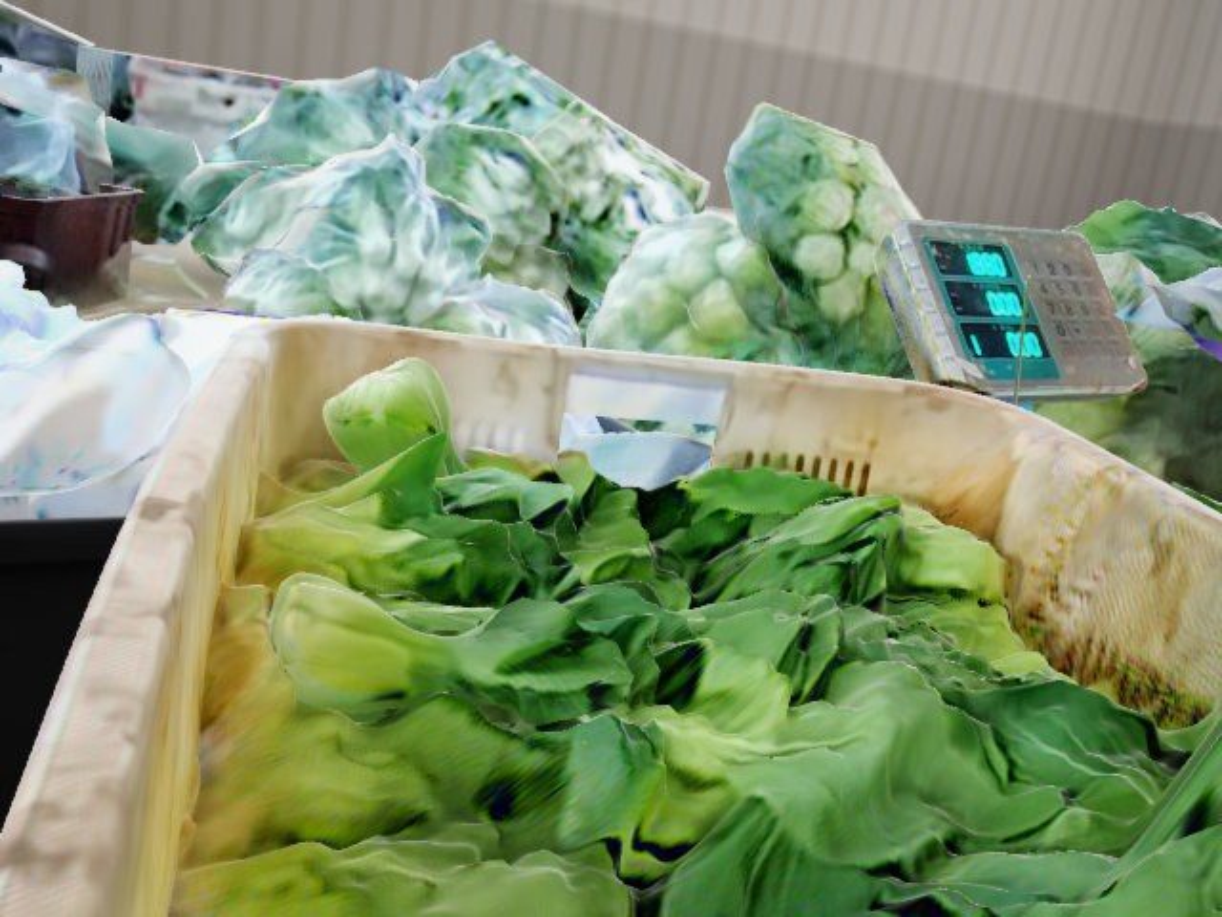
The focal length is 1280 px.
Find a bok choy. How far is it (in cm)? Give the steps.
Position in the image: (774, 490)
Edges: (685, 499), (841, 487)
Span in pixels = sqrt((841 - 685)^2 + (499 - 487)^2) = 156 px
Actual span ≈ 9.1 cm
Depth = focal length * actual span / span in pixels = 1280 * 9.1 / 156 = 74.7 cm
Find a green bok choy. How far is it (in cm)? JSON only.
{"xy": [367, 679], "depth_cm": 46.9}
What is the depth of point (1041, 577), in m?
0.712
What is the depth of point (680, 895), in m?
0.445
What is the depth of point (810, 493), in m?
0.741
